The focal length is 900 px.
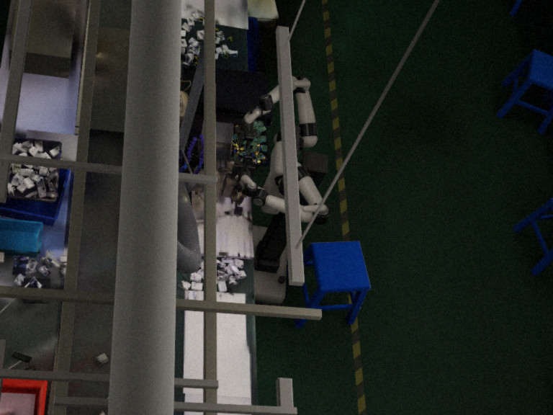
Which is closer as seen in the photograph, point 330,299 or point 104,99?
point 104,99

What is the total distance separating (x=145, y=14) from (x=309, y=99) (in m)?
1.130

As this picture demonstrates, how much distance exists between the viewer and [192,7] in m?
5.354

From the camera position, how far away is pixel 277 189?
175.05 inches

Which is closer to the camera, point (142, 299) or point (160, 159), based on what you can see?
point (142, 299)

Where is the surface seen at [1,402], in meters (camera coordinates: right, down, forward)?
(-1.175, 0.833, 3.851)

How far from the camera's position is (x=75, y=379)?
2.870 meters

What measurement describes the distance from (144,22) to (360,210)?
2.688 m

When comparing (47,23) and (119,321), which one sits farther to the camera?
(47,23)

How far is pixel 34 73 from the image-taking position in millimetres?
4816

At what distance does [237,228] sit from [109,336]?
0.871m

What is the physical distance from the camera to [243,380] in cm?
421.8

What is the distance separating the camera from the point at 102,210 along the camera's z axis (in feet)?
14.773

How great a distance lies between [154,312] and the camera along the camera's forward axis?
283.5 cm

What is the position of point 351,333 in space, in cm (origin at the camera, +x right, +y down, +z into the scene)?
(44.2, 74.6, 534.4)

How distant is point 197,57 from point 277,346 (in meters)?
1.722

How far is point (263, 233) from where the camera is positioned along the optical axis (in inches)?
209.42
